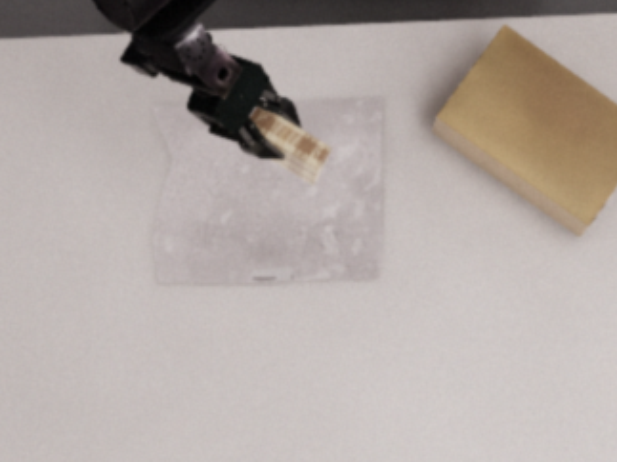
Based on this photo, what's the distance between the beige plaid box at (300, 149) and the brown cardboard carton at (570, 153)?
0.35 meters
How far does the brown cardboard carton at (570, 153) lie from the point of view of this shot?
4.61 meters
How far back from the lens is the beige plaid box at (300, 149)?
4.46 meters
Distance of the spot at pixel (274, 130) from the lens?
4.46 meters
Using depth, how far is the spot at pixel (23, 451) from the spot at pixel (312, 426)?
0.34 meters
